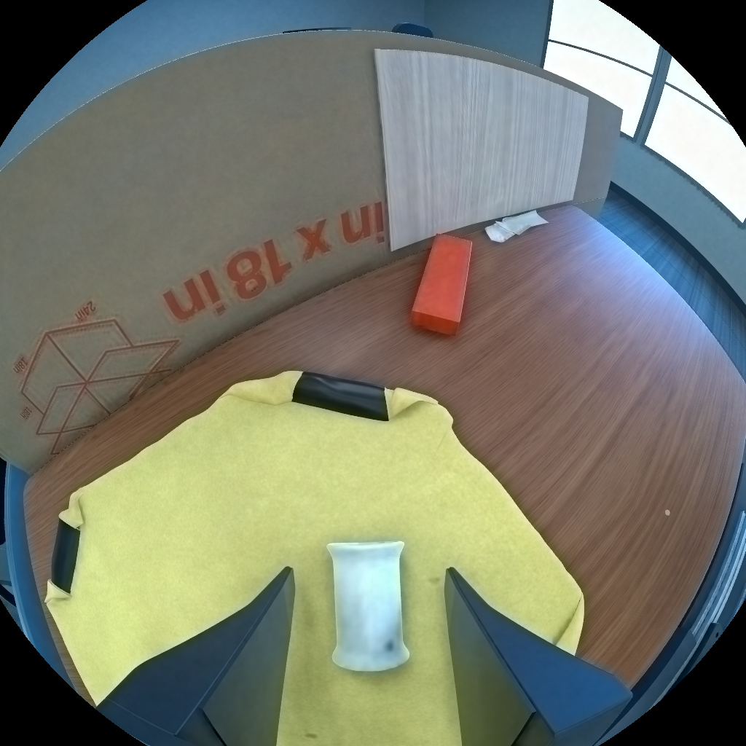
<question>What vertical correction in the tool frame aligns the tool tip with pixel <253, 373>? (Unit: inches)</question>
<answer>3.3 inches up.</answer>
<question>What's the camera depth reading for the red block near <443, 295>? (Unit: inches)</question>
<answer>6.8 inches.</answer>
<question>In gripper coordinates, how is pixel <195, 502> offset from the fingertips? (Unit: inches)</question>
<answer>3.4 inches to the left, 0.7 inches up, 1.1 inches forward.</answer>
